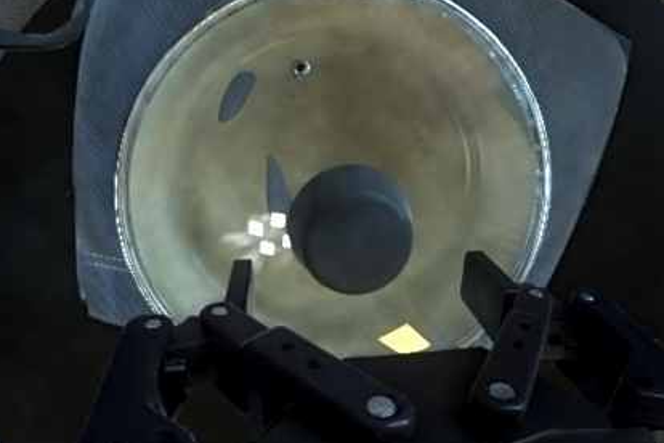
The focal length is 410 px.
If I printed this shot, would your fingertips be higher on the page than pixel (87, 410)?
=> Yes.
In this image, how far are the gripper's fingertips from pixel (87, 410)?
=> About 0.374 m.
